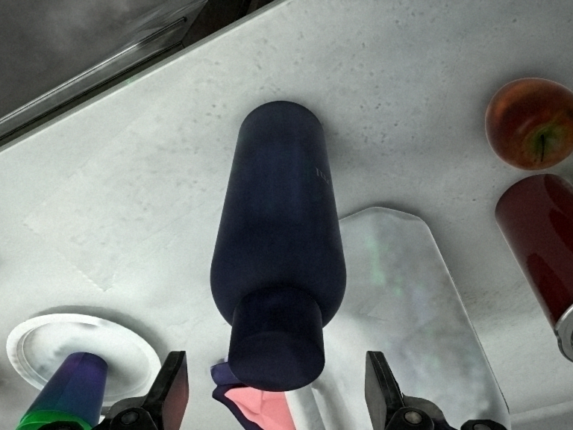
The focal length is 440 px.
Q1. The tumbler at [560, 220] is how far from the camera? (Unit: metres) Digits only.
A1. 0.332

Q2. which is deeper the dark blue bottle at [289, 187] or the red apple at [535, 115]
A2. red apple

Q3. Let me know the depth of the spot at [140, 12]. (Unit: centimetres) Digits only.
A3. 112.6

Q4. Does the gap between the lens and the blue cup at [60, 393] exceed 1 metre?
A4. no

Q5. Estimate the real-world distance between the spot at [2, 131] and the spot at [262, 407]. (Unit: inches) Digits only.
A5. 16.6

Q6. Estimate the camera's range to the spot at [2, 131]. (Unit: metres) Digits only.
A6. 0.471

